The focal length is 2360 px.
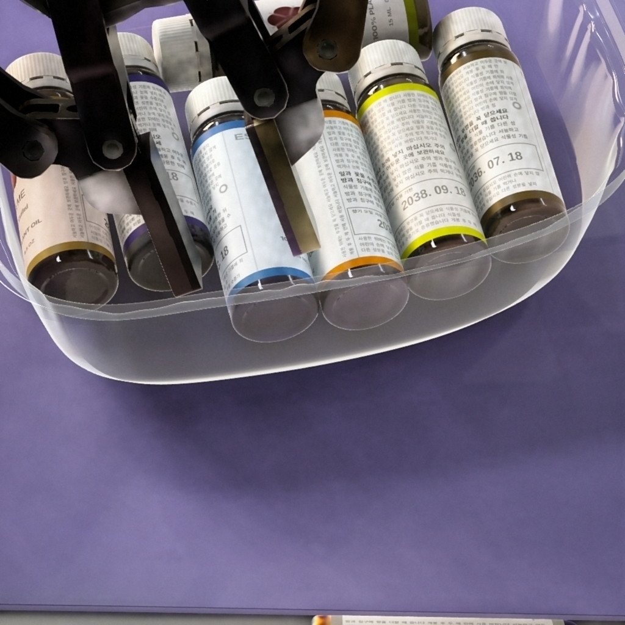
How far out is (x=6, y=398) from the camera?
61.6 centimetres

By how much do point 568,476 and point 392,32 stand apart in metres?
0.145

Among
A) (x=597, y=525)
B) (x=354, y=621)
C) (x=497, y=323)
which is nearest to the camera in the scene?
(x=354, y=621)

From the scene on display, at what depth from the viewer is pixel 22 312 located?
0.633 meters

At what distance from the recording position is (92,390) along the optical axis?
61.8cm

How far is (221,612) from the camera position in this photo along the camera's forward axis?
57.9cm

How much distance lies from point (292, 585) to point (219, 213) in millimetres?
106

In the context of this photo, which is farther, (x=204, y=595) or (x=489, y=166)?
(x=489, y=166)

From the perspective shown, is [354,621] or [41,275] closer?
[354,621]

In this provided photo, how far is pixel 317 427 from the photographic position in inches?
24.07

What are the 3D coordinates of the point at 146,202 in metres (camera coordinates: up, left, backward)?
(0.027, 0.041, -0.584)

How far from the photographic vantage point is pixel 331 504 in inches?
23.50

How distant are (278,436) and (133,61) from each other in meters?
0.119

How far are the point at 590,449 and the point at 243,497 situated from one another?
91 millimetres

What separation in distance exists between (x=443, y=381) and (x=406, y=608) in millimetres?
70

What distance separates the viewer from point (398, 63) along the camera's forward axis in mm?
657

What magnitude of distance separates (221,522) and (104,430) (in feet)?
0.136

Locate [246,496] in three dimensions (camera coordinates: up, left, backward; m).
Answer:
(-0.047, 0.017, -0.598)

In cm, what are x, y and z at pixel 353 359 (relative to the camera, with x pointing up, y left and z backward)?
(-1.3, -1.1, -62.5)

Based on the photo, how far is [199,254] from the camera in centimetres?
61.4

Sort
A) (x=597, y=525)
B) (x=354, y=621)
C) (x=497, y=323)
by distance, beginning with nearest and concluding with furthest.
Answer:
1. (x=354, y=621)
2. (x=597, y=525)
3. (x=497, y=323)

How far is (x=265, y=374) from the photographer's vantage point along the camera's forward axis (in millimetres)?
622
